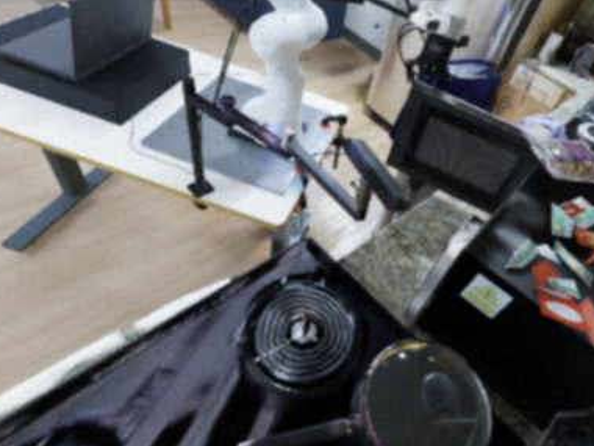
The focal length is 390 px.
closer to viewer the point at (576, 47) vs the round cookware at (432, 395): The round cookware at (432, 395).
range offset the point at (554, 133) behind the point at (282, 75): 12 inches.
the laptop at (116, 33) depth: 51 inches.
farther item, the point at (374, 176) vs the point at (279, 111): The point at (279, 111).
range to the point at (521, 379): 25 inches.
